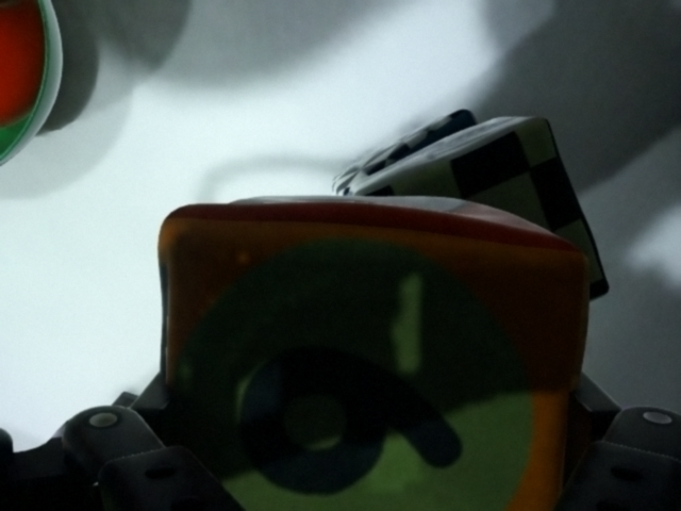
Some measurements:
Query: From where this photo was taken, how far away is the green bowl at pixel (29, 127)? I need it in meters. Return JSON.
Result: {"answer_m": 0.317}
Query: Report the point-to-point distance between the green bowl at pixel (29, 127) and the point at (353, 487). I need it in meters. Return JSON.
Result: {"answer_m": 0.268}
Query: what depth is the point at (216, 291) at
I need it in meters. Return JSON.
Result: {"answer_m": 0.116}
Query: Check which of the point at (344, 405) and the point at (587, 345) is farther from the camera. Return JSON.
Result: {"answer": "point at (587, 345)"}
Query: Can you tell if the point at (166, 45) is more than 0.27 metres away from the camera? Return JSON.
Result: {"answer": true}
